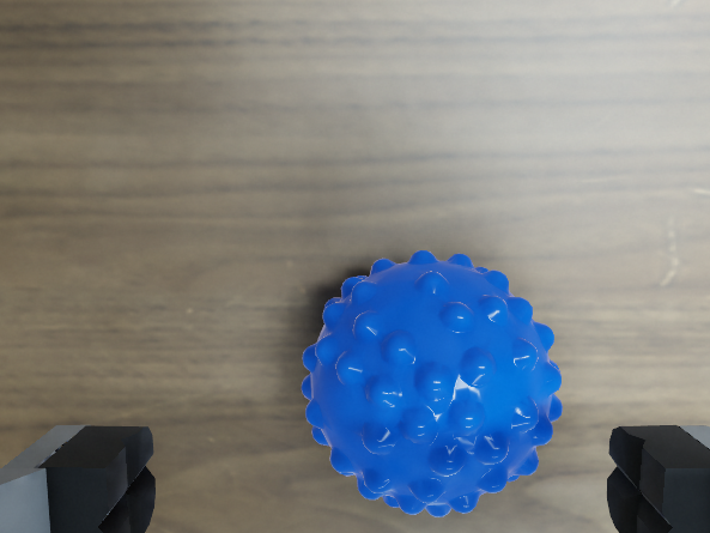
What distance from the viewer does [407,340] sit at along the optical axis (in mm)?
116

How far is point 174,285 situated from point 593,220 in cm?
12.2

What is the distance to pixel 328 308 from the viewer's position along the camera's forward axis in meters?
0.134

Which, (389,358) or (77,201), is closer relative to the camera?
(389,358)

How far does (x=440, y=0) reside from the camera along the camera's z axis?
154 millimetres

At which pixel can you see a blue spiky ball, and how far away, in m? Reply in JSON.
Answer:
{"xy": [430, 334], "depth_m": 0.118}

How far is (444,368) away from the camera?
0.113 metres

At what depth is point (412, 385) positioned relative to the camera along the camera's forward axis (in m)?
0.114

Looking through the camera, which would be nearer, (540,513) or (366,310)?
(366,310)

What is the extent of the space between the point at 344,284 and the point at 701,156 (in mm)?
107

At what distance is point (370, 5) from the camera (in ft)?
0.507

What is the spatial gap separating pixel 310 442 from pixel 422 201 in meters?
0.079

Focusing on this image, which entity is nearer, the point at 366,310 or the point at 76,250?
the point at 366,310

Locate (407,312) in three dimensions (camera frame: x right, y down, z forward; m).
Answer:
(0.011, 0.010, 0.122)

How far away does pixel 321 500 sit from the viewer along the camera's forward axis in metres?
0.175

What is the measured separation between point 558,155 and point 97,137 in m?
0.130

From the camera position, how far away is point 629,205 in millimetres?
161

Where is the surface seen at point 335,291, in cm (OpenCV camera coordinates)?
(-0.5, 0.7, 16.6)
